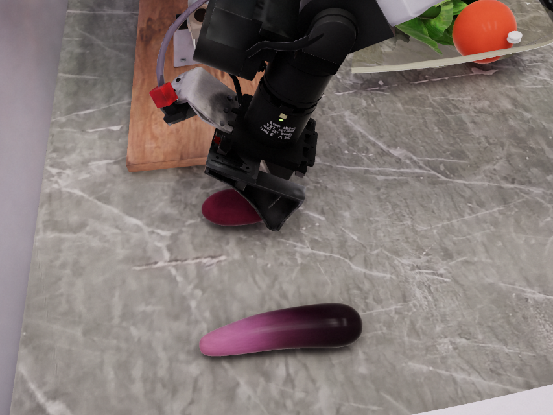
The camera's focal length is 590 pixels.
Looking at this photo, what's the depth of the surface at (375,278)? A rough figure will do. About 63 centimeters.
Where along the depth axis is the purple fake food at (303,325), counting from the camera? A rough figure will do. About 56 centimeters.
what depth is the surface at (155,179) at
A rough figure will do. About 73 centimeters.
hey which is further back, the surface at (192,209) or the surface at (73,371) The surface at (192,209).
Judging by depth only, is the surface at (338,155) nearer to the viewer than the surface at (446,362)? No.
